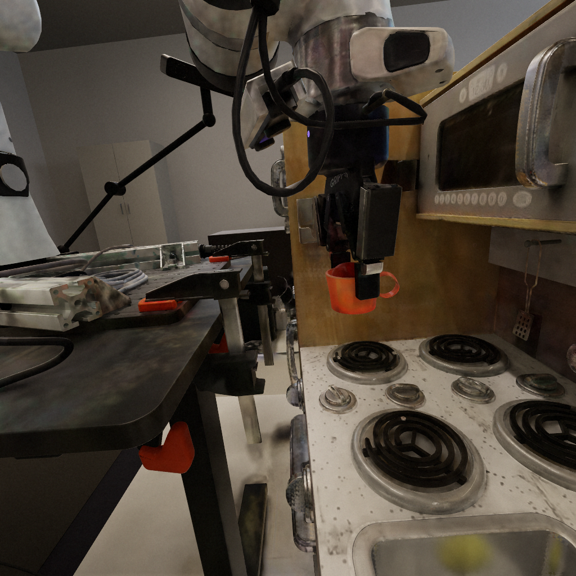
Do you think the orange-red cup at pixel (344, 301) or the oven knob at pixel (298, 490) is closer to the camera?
orange-red cup
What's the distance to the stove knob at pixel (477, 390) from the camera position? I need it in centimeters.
42
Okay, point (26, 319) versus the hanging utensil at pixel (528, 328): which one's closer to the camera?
point (26, 319)
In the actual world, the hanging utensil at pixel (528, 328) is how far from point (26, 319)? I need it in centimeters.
60
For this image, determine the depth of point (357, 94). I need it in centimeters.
25
